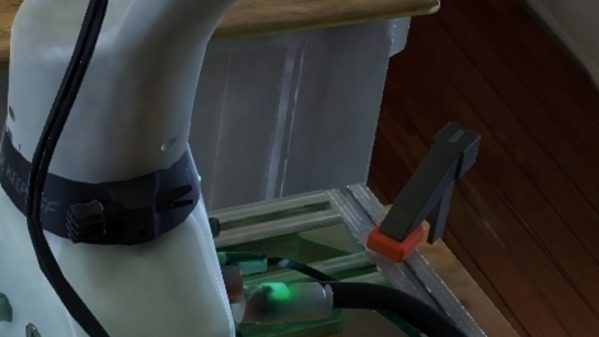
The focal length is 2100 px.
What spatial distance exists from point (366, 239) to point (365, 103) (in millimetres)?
358

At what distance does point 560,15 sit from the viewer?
3.404 metres

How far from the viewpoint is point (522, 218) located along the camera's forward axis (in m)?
3.017

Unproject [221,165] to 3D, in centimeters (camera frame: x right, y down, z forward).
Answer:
(-6.7, -0.2, 180.2)

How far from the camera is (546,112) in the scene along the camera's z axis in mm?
3245

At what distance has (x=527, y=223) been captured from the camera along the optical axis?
118.55 inches

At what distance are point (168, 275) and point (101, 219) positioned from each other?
0.195 ft

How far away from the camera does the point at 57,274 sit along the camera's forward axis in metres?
1.173

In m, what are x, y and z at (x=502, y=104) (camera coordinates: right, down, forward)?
(0.316, -0.099, 3.246)

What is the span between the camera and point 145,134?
121.1 cm

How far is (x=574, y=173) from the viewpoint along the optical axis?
10.244 ft

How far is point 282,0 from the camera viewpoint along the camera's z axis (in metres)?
1.692

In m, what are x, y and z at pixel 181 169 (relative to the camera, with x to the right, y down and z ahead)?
(-0.071, 0.001, 1.255)

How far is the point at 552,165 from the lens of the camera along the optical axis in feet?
10.280

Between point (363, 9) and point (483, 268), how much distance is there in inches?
49.13

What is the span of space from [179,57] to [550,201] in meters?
1.923
